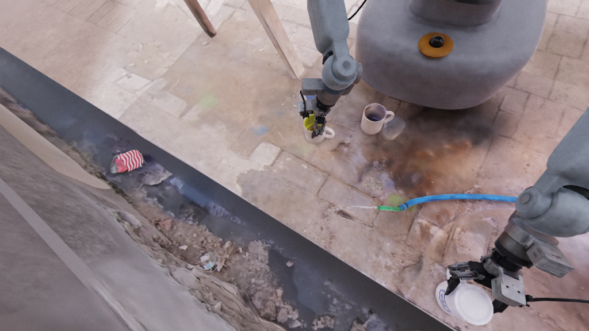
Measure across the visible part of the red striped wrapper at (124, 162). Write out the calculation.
Physical size ≈ 20.4 cm
Edge pixels: (110, 167), (142, 158)
Size in pixels = sqrt((142 - 110)^2 + (167 - 158)^2) = 33 px
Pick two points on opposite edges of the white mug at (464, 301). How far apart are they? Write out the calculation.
Physical size ≈ 8.7 cm
Edge pixels: (458, 317), (472, 284)
Size in pixels = sqrt((472 - 458)^2 + (317 - 284)^2) = 36 px
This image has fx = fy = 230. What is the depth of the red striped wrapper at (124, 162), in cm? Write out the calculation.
Distance = focal length * physical size / size in pixels = 230 * 20.4 / 33 = 142.2 cm
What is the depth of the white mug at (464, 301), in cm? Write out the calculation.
Distance = focal length * physical size / size in pixels = 230 * 8.7 / 36 = 55.6 cm
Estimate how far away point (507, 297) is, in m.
0.446
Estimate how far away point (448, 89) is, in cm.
73.3
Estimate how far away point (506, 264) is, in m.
0.481
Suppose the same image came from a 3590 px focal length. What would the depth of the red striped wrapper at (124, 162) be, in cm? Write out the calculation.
Distance = focal length * physical size / size in pixels = 3590 * 20.4 / 33 = 2219.3 cm
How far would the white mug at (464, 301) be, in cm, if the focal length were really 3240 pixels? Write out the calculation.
Distance = focal length * physical size / size in pixels = 3240 * 8.7 / 36 = 783.0 cm
